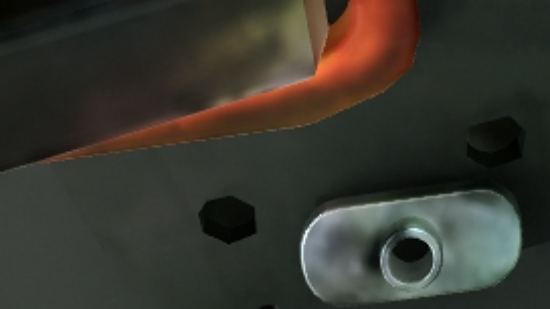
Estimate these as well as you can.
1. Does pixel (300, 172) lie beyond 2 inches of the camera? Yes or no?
yes
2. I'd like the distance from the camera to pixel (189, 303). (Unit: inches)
4.5
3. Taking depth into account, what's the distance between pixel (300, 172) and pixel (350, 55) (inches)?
0.6
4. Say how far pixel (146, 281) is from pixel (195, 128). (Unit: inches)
0.9
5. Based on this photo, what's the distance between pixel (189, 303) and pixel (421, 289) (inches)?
0.9
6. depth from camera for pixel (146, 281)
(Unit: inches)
4.4
